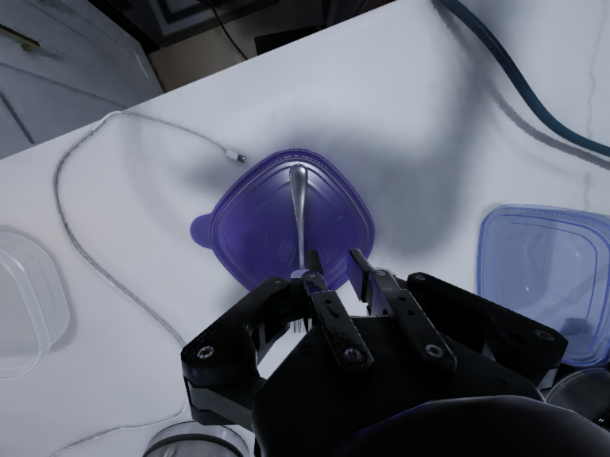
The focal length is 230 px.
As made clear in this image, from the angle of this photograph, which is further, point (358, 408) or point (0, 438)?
point (0, 438)

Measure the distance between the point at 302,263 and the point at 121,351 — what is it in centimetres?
26.4

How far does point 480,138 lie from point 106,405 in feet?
1.92

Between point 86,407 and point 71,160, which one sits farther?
point 86,407

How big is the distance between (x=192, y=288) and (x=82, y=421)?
270 millimetres

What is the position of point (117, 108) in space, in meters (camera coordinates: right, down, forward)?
(-0.476, -0.305, 0.584)

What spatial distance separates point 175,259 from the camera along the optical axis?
0.27 meters

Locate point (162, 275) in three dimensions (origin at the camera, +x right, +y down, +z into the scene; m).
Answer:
(-0.169, 0.056, 0.273)

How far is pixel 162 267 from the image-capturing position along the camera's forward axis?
271mm

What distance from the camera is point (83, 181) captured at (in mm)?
240

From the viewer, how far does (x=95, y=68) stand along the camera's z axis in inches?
22.26

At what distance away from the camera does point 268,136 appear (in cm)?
23.9

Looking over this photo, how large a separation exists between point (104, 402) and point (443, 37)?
601 millimetres

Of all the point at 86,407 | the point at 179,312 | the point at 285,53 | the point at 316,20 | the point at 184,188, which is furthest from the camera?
the point at 316,20

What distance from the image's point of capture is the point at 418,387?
0.215 feet

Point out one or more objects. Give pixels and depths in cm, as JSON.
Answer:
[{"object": "white cable", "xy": [235, 155], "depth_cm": 23.7}, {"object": "metal fork", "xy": [296, 187], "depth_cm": 25.0}]

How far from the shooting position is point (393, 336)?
85 millimetres

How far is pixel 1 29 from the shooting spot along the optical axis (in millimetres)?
346
